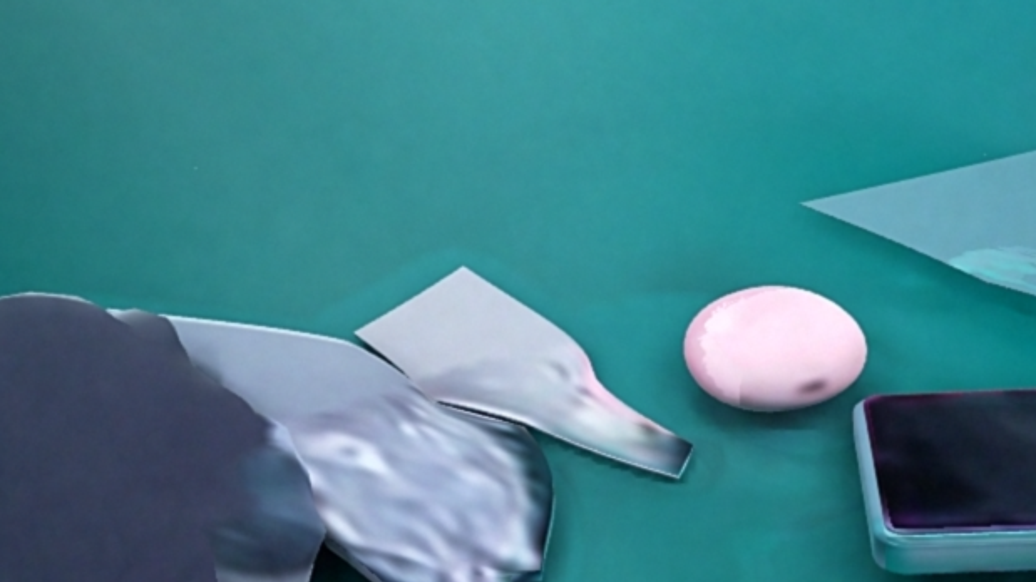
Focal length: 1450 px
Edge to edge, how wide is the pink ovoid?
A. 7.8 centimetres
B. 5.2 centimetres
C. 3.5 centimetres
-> B. 5.2 centimetres
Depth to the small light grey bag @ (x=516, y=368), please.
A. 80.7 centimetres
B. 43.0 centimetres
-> B. 43.0 centimetres
